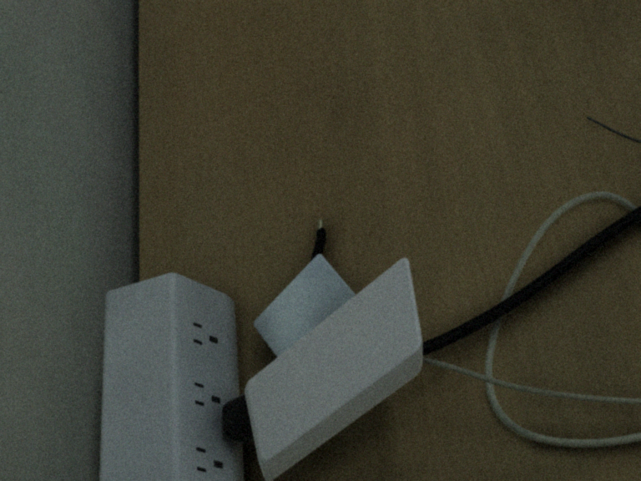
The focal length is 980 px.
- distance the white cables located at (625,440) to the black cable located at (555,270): 11.4 centimetres.
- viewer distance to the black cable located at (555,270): 60.9 centimetres.
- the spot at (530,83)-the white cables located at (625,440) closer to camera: The white cables located at (625,440).
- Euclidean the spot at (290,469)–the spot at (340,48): 34.9 centimetres.
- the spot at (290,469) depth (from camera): 61.9 centimetres.
